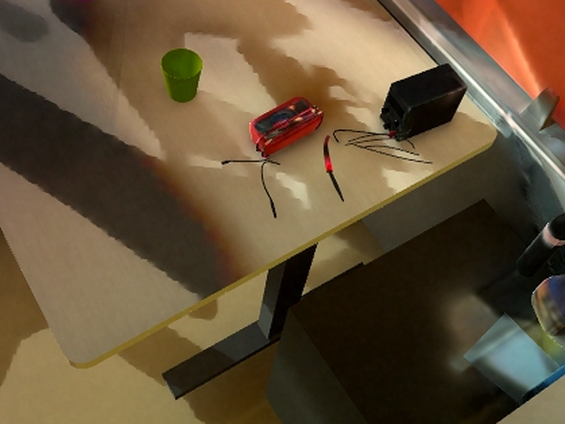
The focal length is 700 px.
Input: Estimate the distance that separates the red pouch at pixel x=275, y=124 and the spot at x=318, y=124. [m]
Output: 0.11 meters
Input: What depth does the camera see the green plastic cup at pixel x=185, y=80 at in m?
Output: 1.28 meters
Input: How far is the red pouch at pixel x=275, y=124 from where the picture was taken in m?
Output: 1.28 meters
